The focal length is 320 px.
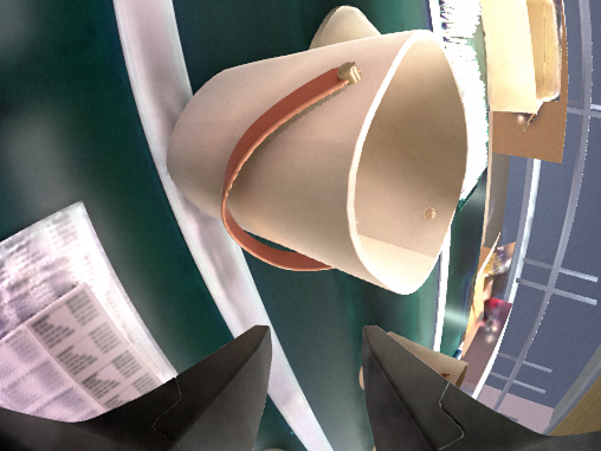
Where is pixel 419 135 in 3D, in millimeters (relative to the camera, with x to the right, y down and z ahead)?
(71, -54, 175)

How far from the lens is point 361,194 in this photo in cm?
20.1

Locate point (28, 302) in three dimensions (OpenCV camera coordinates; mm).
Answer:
(-162, 47, 135)

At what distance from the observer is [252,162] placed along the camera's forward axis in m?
0.117

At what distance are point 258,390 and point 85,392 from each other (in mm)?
186

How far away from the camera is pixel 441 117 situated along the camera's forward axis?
0.156 metres

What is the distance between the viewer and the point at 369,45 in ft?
0.333

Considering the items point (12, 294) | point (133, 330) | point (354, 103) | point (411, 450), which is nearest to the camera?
point (411, 450)

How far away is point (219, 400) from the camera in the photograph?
49 millimetres

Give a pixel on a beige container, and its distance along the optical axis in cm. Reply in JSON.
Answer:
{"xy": [385, 169], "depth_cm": 19.6}

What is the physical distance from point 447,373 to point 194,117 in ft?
1.436

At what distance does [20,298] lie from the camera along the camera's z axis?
13.1 cm

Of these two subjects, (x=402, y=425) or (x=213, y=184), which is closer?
(x=402, y=425)

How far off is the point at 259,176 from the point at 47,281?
147 mm

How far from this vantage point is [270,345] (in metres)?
0.084

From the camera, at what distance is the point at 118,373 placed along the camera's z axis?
7.15 inches

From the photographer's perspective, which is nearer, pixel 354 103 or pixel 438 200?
pixel 354 103

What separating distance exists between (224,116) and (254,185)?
46 mm
